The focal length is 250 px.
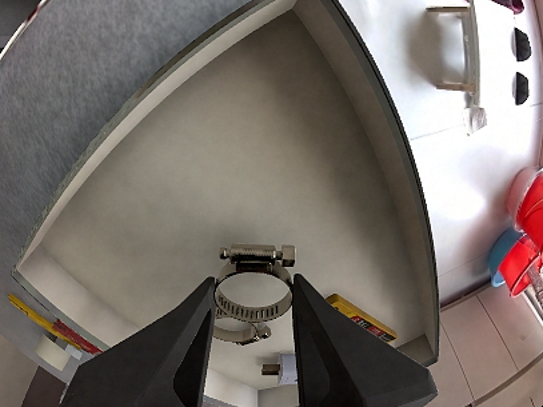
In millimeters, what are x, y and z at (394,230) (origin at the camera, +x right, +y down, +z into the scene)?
(68, 15, 125)

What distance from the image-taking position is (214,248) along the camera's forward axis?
0.12m

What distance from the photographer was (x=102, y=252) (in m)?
0.12

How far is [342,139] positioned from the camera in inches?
3.88

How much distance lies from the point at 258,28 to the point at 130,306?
18.9cm

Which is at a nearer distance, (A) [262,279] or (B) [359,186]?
(B) [359,186]

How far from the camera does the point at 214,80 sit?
8.4cm

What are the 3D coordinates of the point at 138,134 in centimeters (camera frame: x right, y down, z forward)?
(-5.6, -3.0, 9.1)

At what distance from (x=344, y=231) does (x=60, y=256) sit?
7.34 inches

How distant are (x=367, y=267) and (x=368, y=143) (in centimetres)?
7.6

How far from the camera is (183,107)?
0.288 feet

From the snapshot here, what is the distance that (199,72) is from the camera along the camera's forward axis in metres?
0.08

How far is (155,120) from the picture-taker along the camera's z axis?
89mm

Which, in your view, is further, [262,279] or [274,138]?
[262,279]

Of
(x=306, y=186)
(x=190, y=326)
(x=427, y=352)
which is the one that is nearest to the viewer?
(x=190, y=326)

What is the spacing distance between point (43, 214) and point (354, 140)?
0.13 m

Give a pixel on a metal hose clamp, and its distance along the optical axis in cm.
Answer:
(244, 252), 9.3 cm

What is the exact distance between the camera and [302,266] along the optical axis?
13.4 cm

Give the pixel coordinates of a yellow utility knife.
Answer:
(35, 316)
